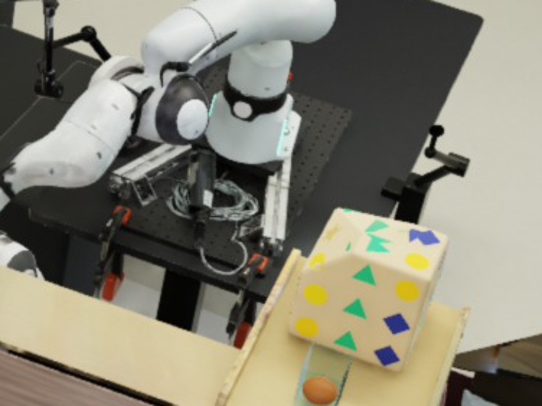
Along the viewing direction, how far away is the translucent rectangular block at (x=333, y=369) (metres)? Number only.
2.46
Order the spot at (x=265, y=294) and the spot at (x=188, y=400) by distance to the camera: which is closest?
spot at (x=188, y=400)
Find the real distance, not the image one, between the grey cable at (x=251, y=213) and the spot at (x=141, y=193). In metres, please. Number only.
0.21
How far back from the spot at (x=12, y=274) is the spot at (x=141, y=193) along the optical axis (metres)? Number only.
0.66
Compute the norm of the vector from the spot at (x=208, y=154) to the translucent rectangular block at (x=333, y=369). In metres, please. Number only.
0.92
